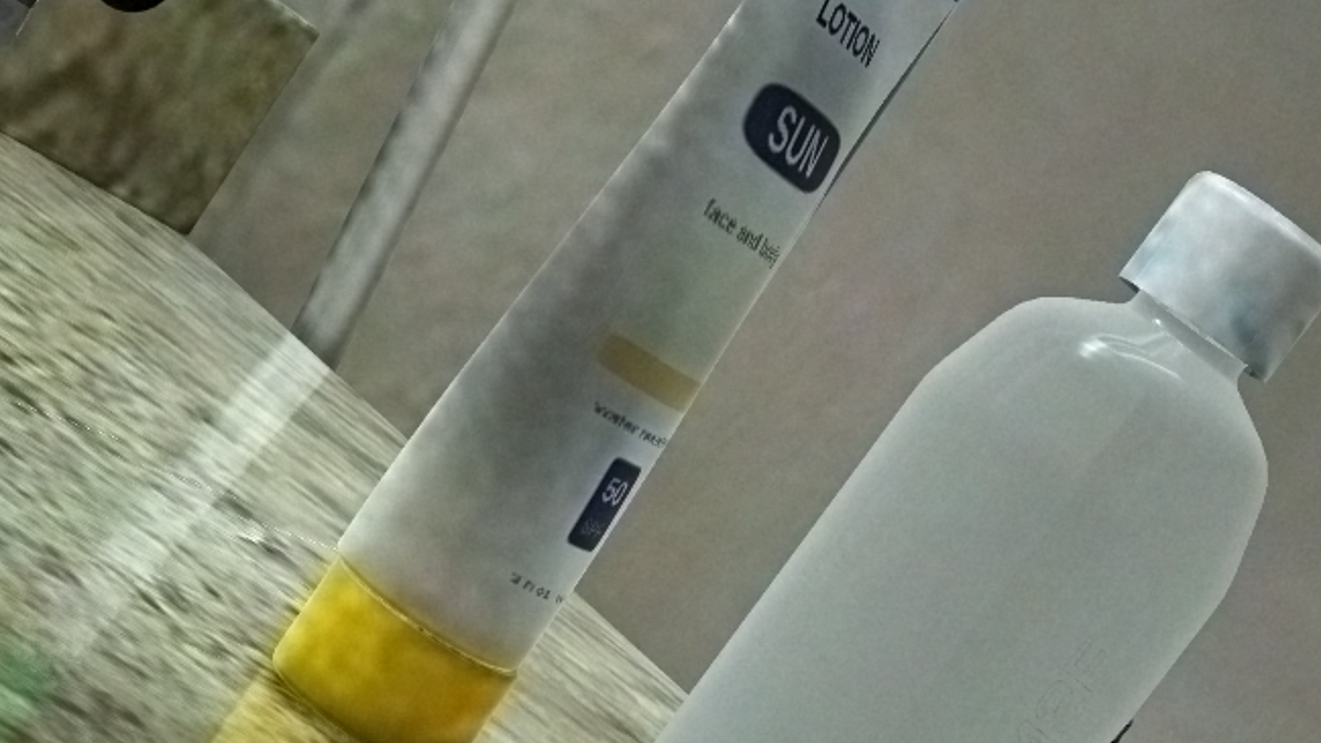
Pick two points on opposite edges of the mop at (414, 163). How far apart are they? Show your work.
True size ≈ 1.8 cm
Endpoints: (380, 146), (433, 173)
Apparent size = √((433 − 380)² + (173 − 146)²) = 59 px
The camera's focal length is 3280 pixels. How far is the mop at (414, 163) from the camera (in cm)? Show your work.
Depth = focal length × true size / apparent size = 3280 × 1.8 / 59 = 100.1 cm
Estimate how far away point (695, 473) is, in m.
1.240
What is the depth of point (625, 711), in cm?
76.4
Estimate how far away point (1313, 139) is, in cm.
133.0
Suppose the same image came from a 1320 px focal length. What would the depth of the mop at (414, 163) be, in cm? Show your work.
Depth = focal length × true size / apparent size = 1320 × 1.8 / 59 = 40.3 cm
